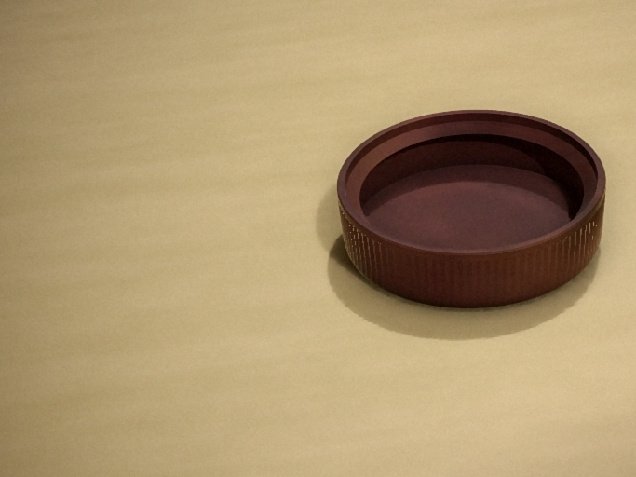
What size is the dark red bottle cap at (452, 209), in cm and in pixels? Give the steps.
Physical span ≈ 4.1 cm
Edges: (338, 209), (604, 209)
Apparent span = 604 - 338 = 266 px
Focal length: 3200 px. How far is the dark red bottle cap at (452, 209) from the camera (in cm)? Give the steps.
Depth = focal length · physical span / apparent span = 3200 · 4.1 / 266 = 49.3 cm
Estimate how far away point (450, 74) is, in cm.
54.4
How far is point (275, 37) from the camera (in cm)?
55.6
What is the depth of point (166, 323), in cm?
48.5
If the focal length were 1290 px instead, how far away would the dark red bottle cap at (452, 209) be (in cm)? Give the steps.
Depth = focal length · physical span / apparent span = 1290 · 4.1 / 266 = 19.9 cm
